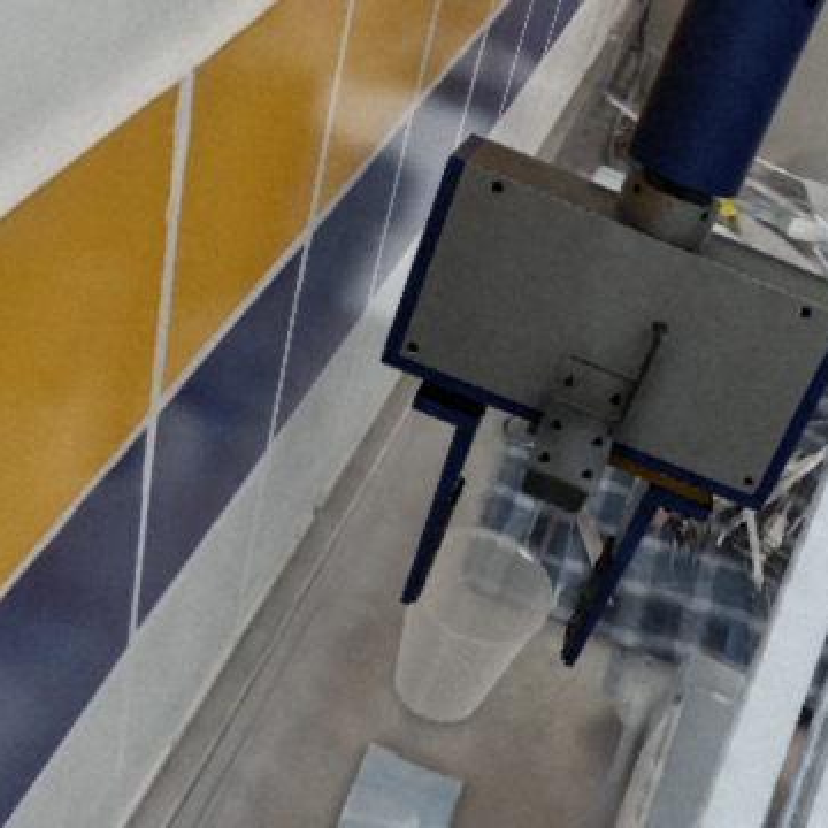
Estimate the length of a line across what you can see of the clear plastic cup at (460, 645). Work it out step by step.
Actual span ≈ 10.1 cm
Edge pixels: (423, 717), (515, 539)
Span in the image = √((515 − 423)² + (717 − 539)²) = 200 px
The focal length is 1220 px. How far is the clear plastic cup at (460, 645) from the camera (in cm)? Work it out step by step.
Depth = focal length × actual span / span in the image = 1220 × 10.1 / 200 = 61.6 cm
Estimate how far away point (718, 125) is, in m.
0.406
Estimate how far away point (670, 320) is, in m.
0.434
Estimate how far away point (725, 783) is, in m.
0.425
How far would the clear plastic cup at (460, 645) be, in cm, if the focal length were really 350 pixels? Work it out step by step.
Depth = focal length × actual span / span in the image = 350 × 10.1 / 200 = 17.7 cm
